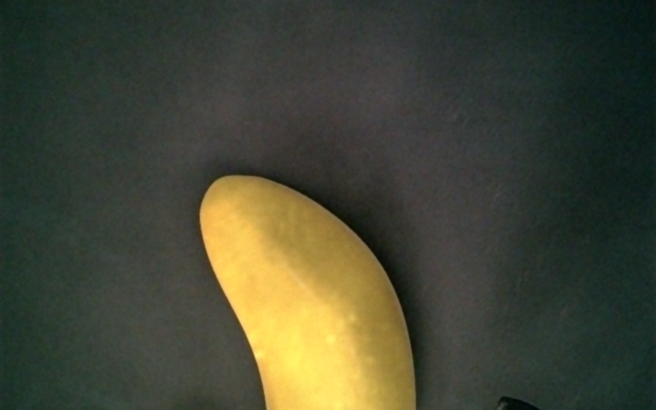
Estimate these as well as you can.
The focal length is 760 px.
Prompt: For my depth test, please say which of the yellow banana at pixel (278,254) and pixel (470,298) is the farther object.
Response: Pixel (470,298), by depth.

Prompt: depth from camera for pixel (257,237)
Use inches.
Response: 5.0 in, roughly.

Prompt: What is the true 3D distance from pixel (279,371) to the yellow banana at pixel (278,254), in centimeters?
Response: Roughly 2.1 cm.

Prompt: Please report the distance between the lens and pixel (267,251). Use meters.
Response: Looks like 0.127 m.

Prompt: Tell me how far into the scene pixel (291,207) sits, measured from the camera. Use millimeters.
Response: About 132 mm.

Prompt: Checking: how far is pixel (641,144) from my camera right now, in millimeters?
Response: It's 149 mm away.

